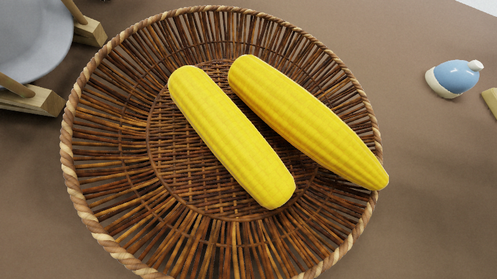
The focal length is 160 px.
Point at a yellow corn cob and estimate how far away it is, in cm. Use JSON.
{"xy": [244, 75], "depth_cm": 15.4}
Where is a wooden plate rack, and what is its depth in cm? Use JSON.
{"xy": [32, 96], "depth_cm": 13.8}
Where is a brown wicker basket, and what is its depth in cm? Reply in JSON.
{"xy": [176, 150], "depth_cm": 16.0}
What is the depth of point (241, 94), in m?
0.165
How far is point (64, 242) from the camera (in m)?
0.126
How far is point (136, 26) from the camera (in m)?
0.151
